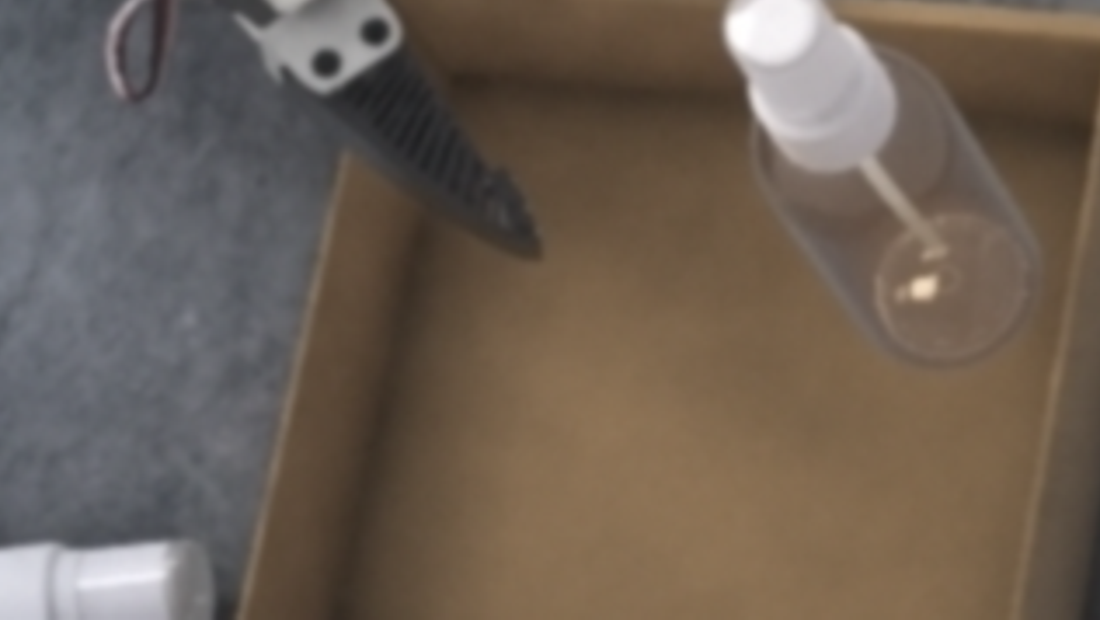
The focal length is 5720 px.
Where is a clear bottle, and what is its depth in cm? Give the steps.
Location: (938, 297)
Edge pixels: (821, 271), (988, 161)
Size in the image = √((988 − 821)² + (271 − 161)²) = 200 px
Real size ≈ 3.7 cm
Distance from the camera = focal length × real size / size in the image = 5720 × 3.7 / 200 = 105.8 cm
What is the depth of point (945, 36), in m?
1.089
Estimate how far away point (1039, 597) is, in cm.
105.0
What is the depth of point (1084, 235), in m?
1.064
